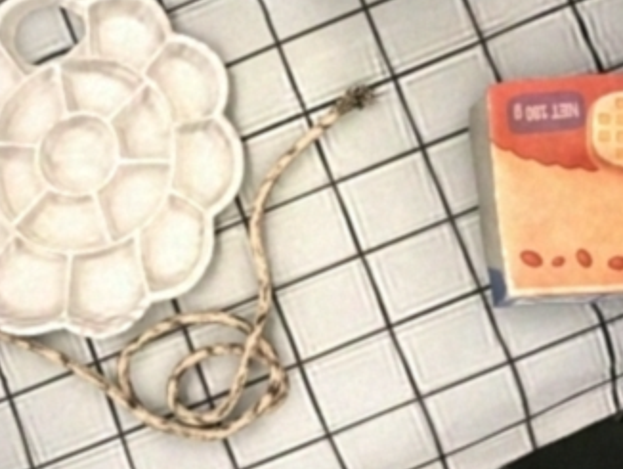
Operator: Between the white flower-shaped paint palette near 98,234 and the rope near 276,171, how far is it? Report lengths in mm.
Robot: 97
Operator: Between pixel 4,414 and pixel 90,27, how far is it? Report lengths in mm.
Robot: 202
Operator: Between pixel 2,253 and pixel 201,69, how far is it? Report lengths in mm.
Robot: 137
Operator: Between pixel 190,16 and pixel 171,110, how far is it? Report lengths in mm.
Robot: 52
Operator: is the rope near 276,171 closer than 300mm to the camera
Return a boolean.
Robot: False
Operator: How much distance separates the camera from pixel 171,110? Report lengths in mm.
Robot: 430
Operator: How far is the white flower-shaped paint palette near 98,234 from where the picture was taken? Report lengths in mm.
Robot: 436
